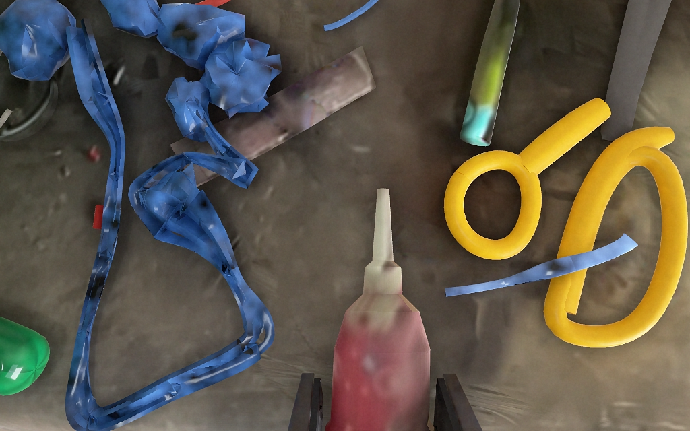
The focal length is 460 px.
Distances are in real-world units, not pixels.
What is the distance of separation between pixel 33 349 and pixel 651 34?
25.1 centimetres

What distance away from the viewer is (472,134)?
169 mm

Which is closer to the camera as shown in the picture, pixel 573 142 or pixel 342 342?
pixel 342 342

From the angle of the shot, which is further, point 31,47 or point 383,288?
point 31,47

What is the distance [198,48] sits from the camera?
0.166 meters

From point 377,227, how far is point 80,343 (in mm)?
115

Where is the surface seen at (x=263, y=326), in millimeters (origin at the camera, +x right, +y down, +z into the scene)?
(-30, 41, 169)

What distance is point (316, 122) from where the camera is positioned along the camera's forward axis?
178mm

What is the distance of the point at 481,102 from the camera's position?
0.171 metres

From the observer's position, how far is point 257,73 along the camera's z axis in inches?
6.50

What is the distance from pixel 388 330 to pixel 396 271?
2.0cm

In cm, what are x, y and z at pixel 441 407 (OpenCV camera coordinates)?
(2.8, 5.6, 13.5)

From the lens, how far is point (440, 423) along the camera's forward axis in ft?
0.452

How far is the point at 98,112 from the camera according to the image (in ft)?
0.549

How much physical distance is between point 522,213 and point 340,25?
10.0cm

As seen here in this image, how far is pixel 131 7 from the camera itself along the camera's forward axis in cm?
16.8

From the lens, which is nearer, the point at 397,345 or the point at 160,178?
the point at 397,345
